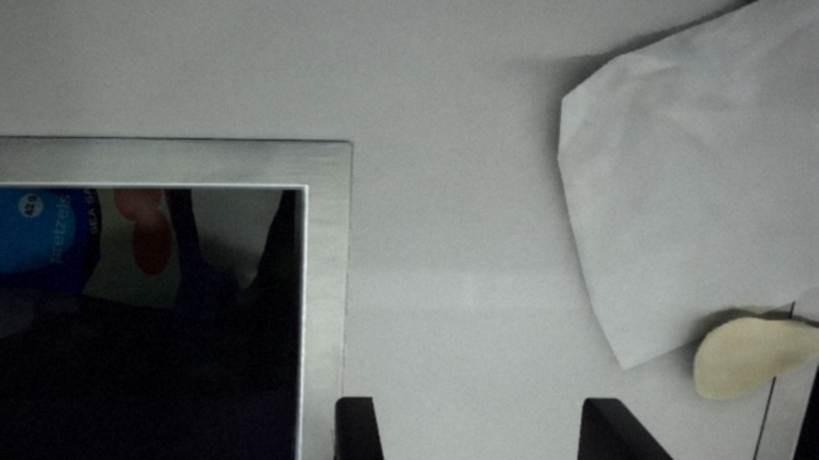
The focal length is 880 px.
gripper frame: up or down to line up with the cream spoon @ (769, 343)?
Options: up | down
down
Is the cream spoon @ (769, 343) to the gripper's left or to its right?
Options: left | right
right
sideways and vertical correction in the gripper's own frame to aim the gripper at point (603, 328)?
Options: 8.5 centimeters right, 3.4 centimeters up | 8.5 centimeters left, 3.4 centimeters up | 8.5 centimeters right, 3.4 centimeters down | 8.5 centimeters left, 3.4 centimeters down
8.5 centimeters right, 3.4 centimeters down
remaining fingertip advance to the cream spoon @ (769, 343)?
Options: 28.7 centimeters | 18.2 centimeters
18.2 centimeters
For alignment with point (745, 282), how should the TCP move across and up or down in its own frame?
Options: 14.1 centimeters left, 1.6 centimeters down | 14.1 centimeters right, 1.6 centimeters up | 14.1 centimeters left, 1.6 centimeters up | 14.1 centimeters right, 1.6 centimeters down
14.1 centimeters right, 1.6 centimeters down
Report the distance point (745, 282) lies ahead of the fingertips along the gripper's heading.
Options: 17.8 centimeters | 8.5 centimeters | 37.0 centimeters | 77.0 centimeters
17.8 centimeters
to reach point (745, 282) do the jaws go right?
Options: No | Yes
Yes
